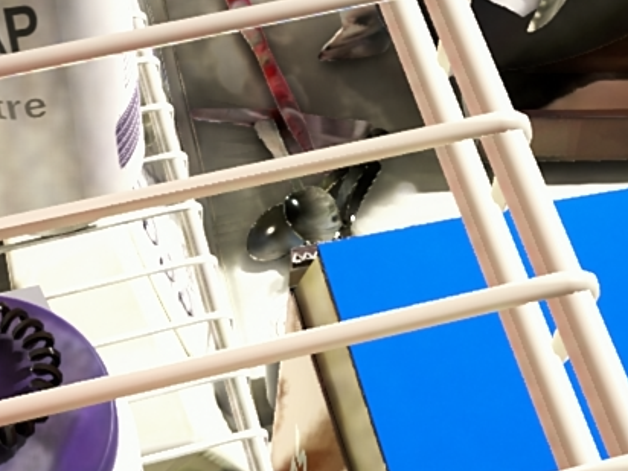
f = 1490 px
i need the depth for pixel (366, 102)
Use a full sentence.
Measured from the camera, pixel (366, 102) is 101.7 cm away.
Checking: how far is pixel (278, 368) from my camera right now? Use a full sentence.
Seen from the camera, pixel (278, 368) lies at a depth of 83.3 cm.
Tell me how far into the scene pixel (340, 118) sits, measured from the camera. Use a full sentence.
Pixel (340, 118) has a depth from the camera of 100.9 cm.
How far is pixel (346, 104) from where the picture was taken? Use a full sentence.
The range from the camera to pixel (346, 104) is 101.5 cm.
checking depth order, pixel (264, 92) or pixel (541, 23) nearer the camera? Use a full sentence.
When pixel (264, 92) and pixel (541, 23) are compared by distance to the camera, the closer is pixel (541, 23).
